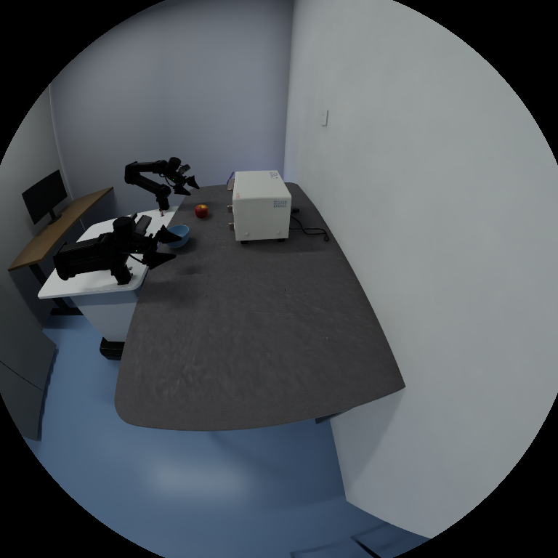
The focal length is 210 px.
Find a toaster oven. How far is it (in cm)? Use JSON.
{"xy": [256, 201], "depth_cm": 66.6}
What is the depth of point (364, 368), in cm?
45.8
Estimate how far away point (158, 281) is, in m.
0.64
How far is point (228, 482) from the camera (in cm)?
67.9
